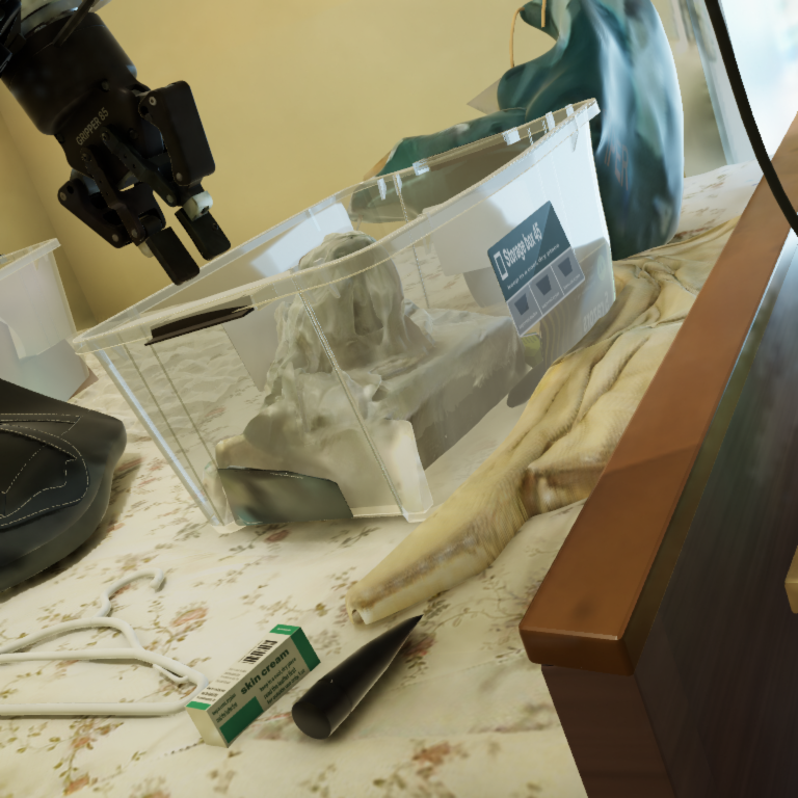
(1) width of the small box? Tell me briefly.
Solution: The estimated width of the small box is 4.3 centimetres.
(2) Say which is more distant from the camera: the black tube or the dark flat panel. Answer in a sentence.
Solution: Of the black tube and the dark flat panel, the camera is farther from the dark flat panel.
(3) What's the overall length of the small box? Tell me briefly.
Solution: Along its longest axis, the small box measures 10.7 centimetres.
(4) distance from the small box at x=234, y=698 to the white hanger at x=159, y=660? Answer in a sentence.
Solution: Taking depth into account, the small box at x=234, y=698 and the white hanger at x=159, y=660 are 15.9 centimetres apart.
